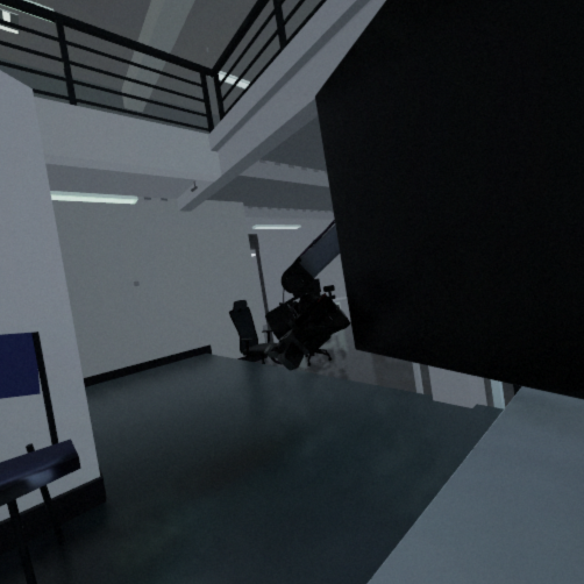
Can you tell if the point at (453, 21) is more than 20 inches away from the camera?
No.

From the camera's viewpoint, is the point at (572, 391) closer in than the point at (481, 339)?
Yes.

I'd like to know which is nearer the camera: the point at (496, 71) or the point at (348, 99). Tell me briefly.
The point at (496, 71).

So how far away from us is the point at (463, 306) in this picture? Give it in inches. Answer in a sentence.
It's roughly 13.5 inches from the lens.

Can you tell how far the point at (519, 219) is from the camera? Give it in inches. Tell me briefly.
10.9 inches or so.

